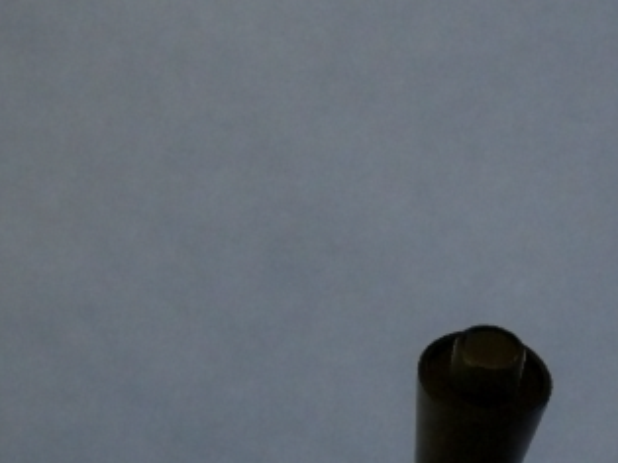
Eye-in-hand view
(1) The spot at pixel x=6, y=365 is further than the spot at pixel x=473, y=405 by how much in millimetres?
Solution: 98 mm.
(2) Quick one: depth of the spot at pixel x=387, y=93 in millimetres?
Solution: 242 mm.
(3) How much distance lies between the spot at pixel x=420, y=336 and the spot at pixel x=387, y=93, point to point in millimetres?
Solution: 65 mm.
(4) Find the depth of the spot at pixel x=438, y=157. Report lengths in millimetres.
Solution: 246 mm.
